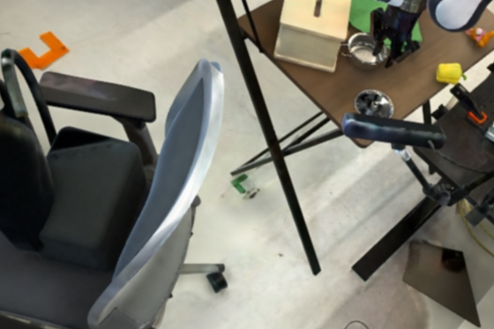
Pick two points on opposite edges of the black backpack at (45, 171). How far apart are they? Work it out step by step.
Physical size ~ 27.9 cm
Edge pixels: (0, 231), (80, 128)
Apparent size = sqrt((80 - 0)**2 + (231 - 128)**2) = 130 px
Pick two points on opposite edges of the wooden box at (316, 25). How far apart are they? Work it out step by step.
Physical size ~ 14.9 cm
Edge pixels: (280, 18), (346, 32)
Apparent size = sqrt((346 - 280)**2 + (32 - 18)**2) = 67 px
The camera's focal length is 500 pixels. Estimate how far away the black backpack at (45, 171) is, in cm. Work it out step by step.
Distance = focal length * physical size / apparent size = 500 * 27.9 / 130 = 107.3 cm
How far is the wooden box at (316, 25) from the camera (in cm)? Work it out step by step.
Distance = focal length * physical size / apparent size = 500 * 14.9 / 67 = 111.2 cm
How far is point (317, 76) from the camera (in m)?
1.196
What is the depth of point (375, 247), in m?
1.787
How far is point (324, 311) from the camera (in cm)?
171.8
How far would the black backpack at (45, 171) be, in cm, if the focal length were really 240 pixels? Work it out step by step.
Distance = focal length * physical size / apparent size = 240 * 27.9 / 130 = 51.5 cm
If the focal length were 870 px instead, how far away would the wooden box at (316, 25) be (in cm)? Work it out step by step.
Distance = focal length * physical size / apparent size = 870 * 14.9 / 67 = 193.5 cm
